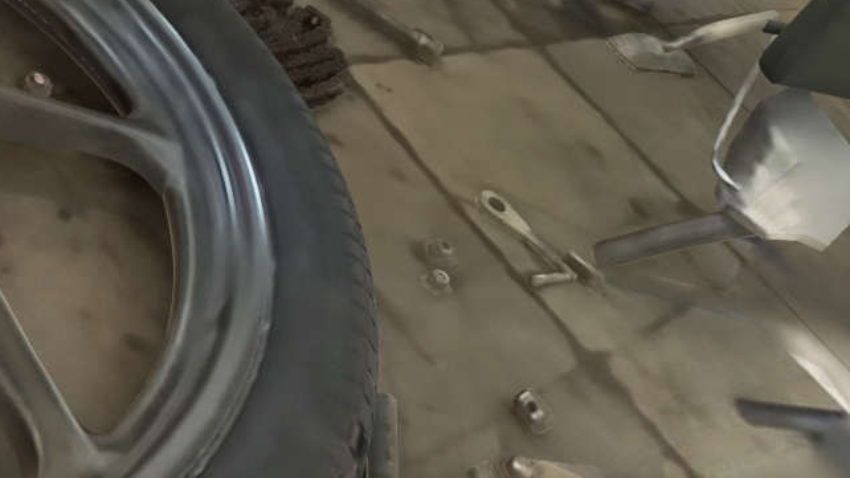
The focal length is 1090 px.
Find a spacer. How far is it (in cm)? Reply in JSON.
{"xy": [531, 413], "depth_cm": 62.9}
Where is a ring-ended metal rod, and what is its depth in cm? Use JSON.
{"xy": [507, 215], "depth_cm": 77.7}
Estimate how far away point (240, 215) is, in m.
0.526
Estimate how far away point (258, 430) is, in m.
0.427
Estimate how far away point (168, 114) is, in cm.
57.9
